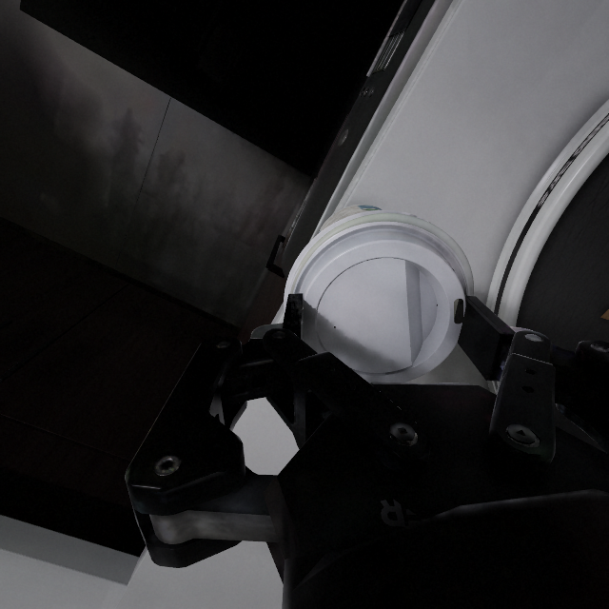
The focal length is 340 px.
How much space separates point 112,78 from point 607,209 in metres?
1.194

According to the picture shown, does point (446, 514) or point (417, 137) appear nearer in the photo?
point (446, 514)

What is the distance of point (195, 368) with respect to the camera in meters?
0.101

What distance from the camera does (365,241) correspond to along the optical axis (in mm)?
143

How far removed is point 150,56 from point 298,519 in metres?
1.213

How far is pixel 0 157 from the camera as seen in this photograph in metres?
1.065

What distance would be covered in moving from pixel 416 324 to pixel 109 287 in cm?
119.2

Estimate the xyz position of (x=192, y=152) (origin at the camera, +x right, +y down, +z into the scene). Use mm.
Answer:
(-341, -463, 1050)

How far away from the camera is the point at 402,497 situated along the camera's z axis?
0.067 m

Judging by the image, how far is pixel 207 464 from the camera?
0.071 meters

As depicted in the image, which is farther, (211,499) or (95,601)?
(95,601)

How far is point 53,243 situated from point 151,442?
138.7cm

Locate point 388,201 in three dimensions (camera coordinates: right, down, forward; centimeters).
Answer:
(6.5, -8.0, 26.7)

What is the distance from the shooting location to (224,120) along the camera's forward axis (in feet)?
3.304

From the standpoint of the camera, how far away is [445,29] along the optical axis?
8.74 inches

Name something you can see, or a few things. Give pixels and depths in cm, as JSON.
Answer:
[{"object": "paper cup", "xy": [358, 222], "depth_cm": 14.8}]

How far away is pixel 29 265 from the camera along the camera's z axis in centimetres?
102.8

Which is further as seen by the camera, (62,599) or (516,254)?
(62,599)
